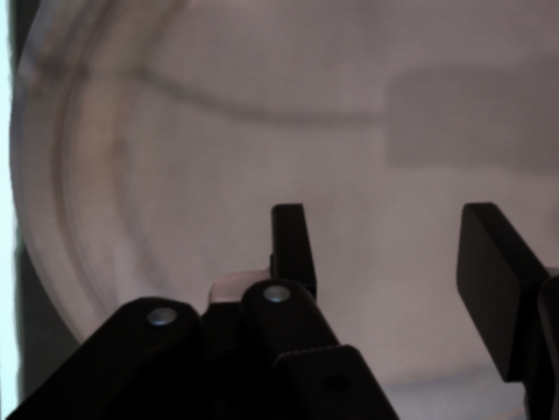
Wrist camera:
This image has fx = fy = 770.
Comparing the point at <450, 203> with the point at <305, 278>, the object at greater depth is the point at <450, 203>.
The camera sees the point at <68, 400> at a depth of 10.0 cm.
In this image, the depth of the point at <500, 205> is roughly 24.4 cm.
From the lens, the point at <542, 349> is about 12.9 cm away.
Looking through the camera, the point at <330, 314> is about 26.6 cm away.
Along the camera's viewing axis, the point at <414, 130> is 23.2 cm out.
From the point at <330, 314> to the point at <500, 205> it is 6.8 cm.
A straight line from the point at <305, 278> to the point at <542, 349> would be 4.1 cm long.
